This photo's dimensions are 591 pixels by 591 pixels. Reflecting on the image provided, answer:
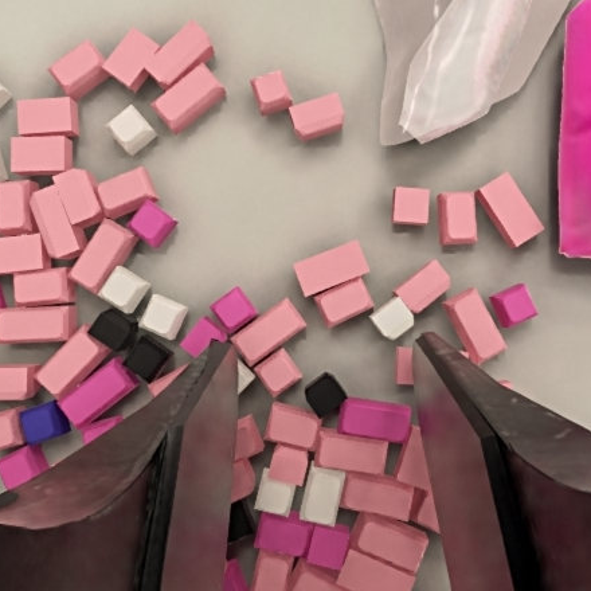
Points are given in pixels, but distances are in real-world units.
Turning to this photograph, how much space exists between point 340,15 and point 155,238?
73 millimetres

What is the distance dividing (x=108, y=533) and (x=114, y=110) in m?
0.120

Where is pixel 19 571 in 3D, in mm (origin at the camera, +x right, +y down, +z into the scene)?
(-20, 20, 53)

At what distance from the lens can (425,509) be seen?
0.514 ft

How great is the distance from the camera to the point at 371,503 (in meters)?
0.157

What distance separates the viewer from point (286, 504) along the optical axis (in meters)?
0.158

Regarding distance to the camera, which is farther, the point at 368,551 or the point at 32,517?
the point at 368,551

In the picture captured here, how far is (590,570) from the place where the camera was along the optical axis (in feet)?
0.209

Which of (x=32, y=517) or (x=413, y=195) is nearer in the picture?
(x=32, y=517)

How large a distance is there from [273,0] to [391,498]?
0.125 meters

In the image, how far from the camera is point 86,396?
15.9 centimetres

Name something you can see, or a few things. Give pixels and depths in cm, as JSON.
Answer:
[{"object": "small black block", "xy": [329, 394], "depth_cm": 15.6}]

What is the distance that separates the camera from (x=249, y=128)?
0.544 ft

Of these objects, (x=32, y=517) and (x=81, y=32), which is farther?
(x=81, y=32)

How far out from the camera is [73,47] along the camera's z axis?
16.7 cm

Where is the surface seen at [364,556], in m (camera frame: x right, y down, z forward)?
(0.016, 0.059, 0.157)

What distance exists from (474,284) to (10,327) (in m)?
0.111

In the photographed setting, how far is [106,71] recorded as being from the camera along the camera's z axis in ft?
0.531
